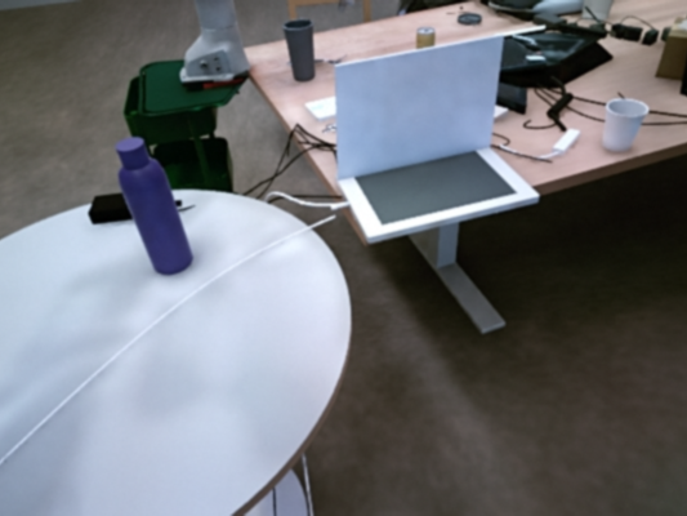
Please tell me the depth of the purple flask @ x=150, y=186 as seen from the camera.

0.853 meters

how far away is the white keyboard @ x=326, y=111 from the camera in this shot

1.423 meters

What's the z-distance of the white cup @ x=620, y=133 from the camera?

1.158 meters

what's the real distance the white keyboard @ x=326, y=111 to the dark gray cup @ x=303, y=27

0.330 meters

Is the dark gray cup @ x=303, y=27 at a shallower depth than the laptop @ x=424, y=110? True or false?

false

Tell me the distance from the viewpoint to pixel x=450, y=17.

1.961 meters

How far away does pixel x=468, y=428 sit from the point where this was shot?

1.515 meters

